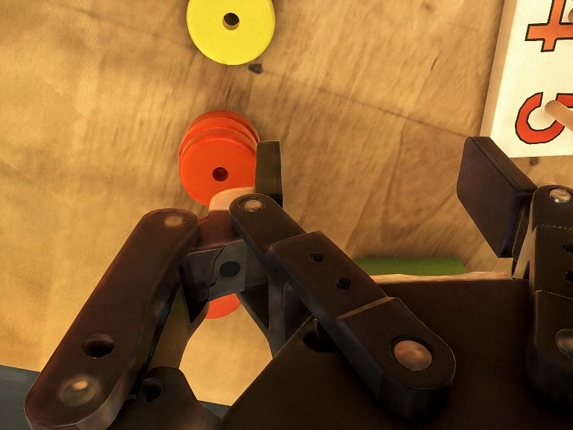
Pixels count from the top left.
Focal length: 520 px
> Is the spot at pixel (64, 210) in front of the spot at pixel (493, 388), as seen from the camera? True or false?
False
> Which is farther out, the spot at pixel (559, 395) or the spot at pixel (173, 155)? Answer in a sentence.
Of the spot at pixel (559, 395) and the spot at pixel (173, 155), the more remote from the camera is the spot at pixel (173, 155).
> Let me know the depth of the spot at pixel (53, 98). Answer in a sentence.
The distance from the camera to the spot at pixel (53, 98) comes out to 23.9 centimetres.
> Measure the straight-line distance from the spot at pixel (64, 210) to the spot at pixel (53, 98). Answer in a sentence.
The actual distance between the spot at pixel (64, 210) and the spot at pixel (53, 98) is close to 6.1 centimetres.
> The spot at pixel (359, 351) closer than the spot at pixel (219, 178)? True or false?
True
